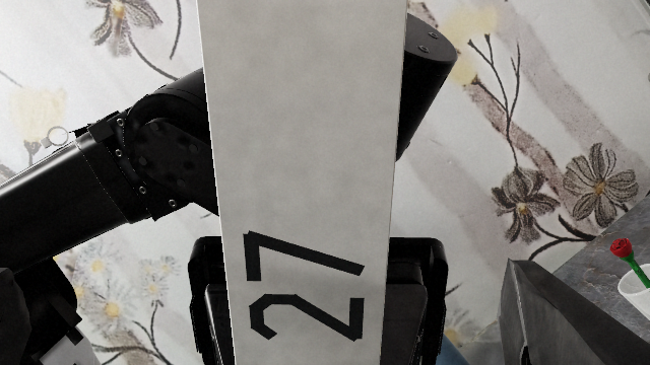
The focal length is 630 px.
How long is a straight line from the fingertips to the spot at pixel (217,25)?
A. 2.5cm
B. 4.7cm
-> B
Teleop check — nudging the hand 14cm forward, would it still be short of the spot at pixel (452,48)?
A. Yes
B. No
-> A
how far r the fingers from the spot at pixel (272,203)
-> 2.3cm
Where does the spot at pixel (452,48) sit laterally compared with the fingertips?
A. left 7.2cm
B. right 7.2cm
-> B
